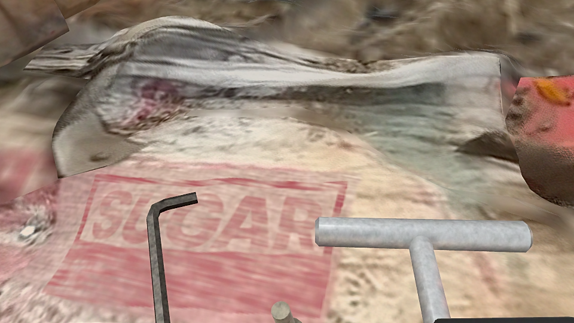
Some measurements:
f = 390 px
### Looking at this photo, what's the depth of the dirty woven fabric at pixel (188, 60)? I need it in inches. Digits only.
12.7

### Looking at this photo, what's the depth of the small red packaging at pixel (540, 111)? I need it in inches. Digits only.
11.8

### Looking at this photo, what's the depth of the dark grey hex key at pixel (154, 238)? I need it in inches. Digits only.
7.6

